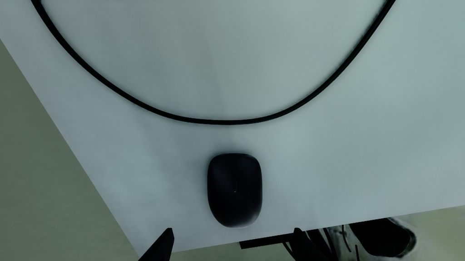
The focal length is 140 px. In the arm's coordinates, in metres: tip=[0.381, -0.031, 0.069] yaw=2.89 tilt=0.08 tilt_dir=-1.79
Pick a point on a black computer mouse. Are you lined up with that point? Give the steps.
Black computer mouse: at (229, 208)
Where the gripper would land: (233, 187)
Gap right in the image ≈ -0.005 m
Gap up in the image ≈ -0.030 m
Image right, in the arm's axes = (cos(yaw), sin(yaw)) = (cos(2.89), sin(2.89)) = (-0.969, 0.249)
Image up, in the arm's axes = (-sin(yaw), cos(yaw)) = (-0.249, -0.969)
Move = gap right * image right + gap up * image up = -0.005 * (-0.969, 0.249) + (-0.030) * (-0.249, -0.969) = (0.012, 0.028) m
New position = tip + move = (0.381, -0.031) + (0.012, 0.028) = (0.393, -0.003) m
Distance to move = sqrt(0.012^2 + 0.028^2) = 0.030 m
Lined up (within 0.02 m)? 0.030 >= 0.02, so no
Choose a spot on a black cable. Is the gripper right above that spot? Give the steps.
Black cable: at (121, 93)
Where the gripper would land: (233, 187)
Gap right in the image ≈ -0.118 m
Gap up in the image ≈ 0.098 m
Image right, in the arm's axes = (cos(yaw), sin(yaw)) = (cos(2.89), sin(2.89)) = (-0.969, 0.249)
Image up, in the arm's axes = (-sin(yaw), cos(yaw)) = (-0.249, -0.969)
Move = gap right * image right + gap up * image up = -0.118 * (-0.969, 0.249) + 0.098 * (-0.249, -0.969) = (0.090, -0.124) m
New position = tip + move = (0.381, -0.031) + (0.090, -0.124) = (0.471, -0.155) m
Distance to move = sqrt(0.090^2 + (-0.124)^2) = 0.153 m
Lined up (within 0.02 m)? 0.153 >= 0.02, so no
